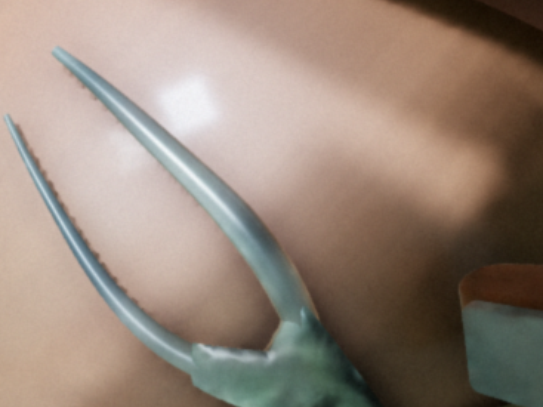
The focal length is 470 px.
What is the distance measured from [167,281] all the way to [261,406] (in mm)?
37

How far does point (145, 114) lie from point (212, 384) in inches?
2.52

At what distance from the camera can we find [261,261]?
0.103 metres

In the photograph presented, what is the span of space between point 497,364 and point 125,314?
3.20 inches

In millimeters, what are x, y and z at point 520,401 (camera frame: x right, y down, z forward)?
(51, 41, 81)

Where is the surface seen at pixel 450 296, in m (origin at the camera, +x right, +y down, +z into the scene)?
(0.047, 0.025, 0.117)

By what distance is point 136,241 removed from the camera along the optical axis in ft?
0.358

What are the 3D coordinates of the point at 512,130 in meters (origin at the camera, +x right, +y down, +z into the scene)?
(0.069, -0.020, 0.121)

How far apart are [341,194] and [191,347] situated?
0.051m

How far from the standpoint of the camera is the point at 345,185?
11.5cm

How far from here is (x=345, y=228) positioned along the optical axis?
11.5 cm

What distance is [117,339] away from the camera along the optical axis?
10.8 centimetres

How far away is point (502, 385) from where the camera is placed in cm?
8.5

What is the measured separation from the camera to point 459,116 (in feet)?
0.392

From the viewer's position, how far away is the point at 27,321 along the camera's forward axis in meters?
0.105

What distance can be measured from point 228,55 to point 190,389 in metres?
0.084

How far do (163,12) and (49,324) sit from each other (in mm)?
85

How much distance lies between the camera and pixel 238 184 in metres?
0.112
